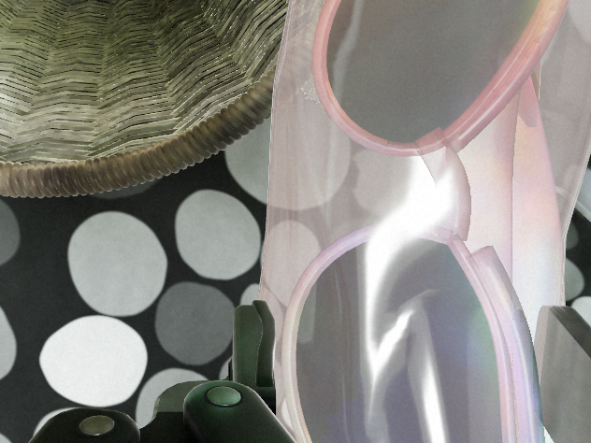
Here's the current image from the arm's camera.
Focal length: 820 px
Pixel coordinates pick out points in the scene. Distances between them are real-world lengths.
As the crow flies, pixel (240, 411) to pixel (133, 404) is 55.1 centimetres.
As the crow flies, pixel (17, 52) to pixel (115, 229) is 21.6 centimetres.
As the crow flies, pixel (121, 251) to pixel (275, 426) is 52.3 centimetres.
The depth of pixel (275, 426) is 11.2 centimetres.
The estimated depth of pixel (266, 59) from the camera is 31.4 centimetres.
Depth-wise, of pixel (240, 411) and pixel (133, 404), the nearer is pixel (240, 411).
